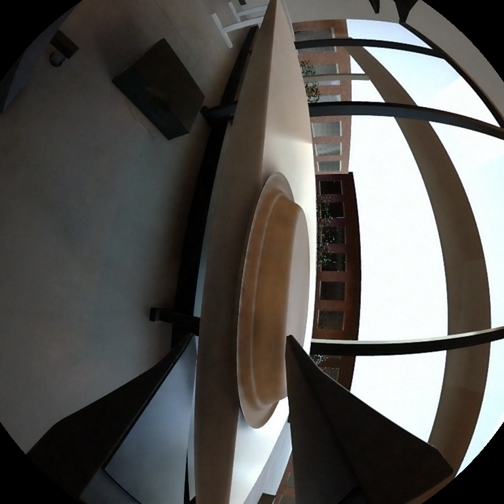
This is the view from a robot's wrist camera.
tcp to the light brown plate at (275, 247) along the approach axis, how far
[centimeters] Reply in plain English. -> In the pointing direction, the distance still to close between the jaws and the light brown plate at (275, 247) is 3.2 centimeters.
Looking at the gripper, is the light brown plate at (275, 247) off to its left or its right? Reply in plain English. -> For alignment with the light brown plate at (275, 247), the direction of travel is right.
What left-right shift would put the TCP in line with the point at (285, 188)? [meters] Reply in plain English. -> The lateral move that lines the hand up with the point at (285, 188) is 0.039 meters right.
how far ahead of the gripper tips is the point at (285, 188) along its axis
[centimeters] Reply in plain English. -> Projected onto the approach axis, the distance from the fingertips to the point at (285, 188) comes to 12.4 centimeters.
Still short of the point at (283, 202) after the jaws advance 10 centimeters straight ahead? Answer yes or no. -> No
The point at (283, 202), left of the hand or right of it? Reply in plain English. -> Relative to the end effector, the point at (283, 202) falls on the right.
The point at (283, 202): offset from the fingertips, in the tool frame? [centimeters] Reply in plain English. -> The hand-frame displacement from the fingertips to the point at (283, 202) is 2.7 centimeters right, 7.2 centimeters up and 6.7 centimeters forward.
